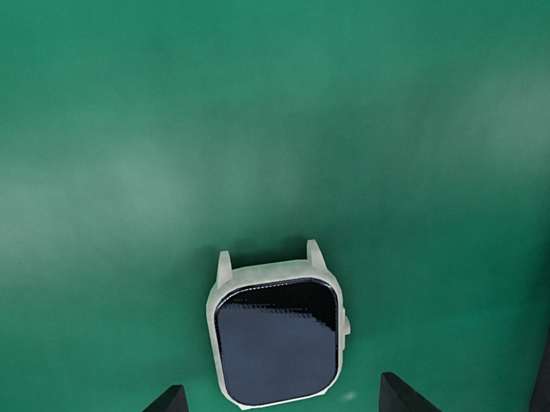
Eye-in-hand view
What is the remaining forward travel for the fingers to reach point (346, 17)? No need to be exact. 3 centimetres
is it lined up with point (4, 138) within 4.4 centimetres or not
True or false? False
Is point (346, 17) on the gripper's line, within 4 centimetres? True or false? False
